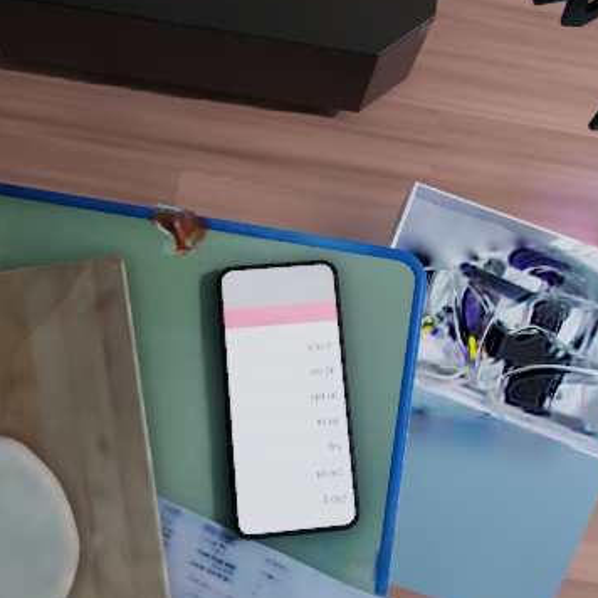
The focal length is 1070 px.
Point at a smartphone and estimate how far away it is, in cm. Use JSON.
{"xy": [293, 383], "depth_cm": 65.0}
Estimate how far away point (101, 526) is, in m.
0.611
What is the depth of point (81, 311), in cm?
63.7
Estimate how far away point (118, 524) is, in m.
0.612
